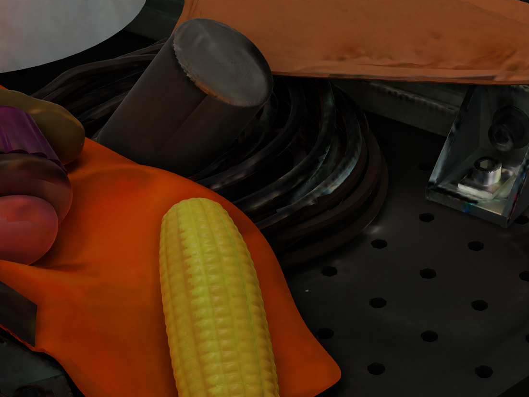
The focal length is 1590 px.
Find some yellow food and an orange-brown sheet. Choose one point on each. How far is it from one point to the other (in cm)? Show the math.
Yellow food: pixel (226, 361), depth ~ 48.2 cm
Orange-brown sheet: pixel (507, 37), depth ~ 63.6 cm
Difference in the image plane ~ 14.7 cm
Depth difference = 63.6 - 48.2 = 15.4 cm
Distance = sqrt(difference in the image plane**2 + depth difference**2) = sqrt(14.7**2 + 15.4**2) = 21.3 cm
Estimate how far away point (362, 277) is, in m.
0.576
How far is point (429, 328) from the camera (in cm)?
55.0
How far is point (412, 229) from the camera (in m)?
0.602
